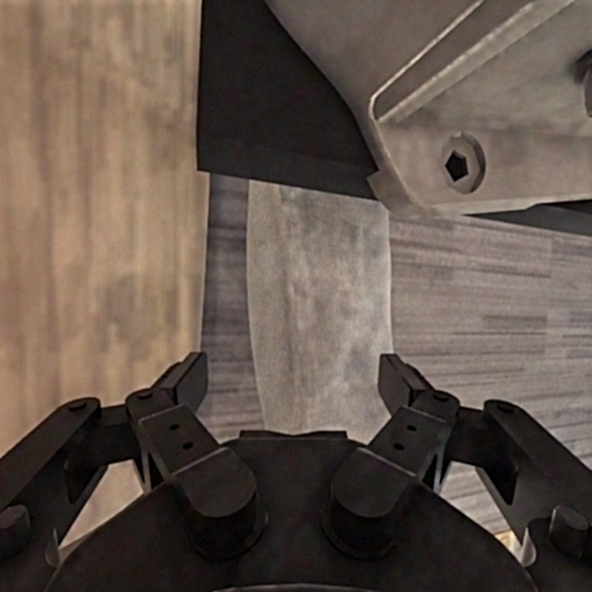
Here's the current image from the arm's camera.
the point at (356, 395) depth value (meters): 0.19
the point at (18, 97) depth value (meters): 0.10
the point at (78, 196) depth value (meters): 0.12
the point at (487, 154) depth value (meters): 0.08
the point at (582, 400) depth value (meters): 0.82
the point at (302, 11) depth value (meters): 0.06
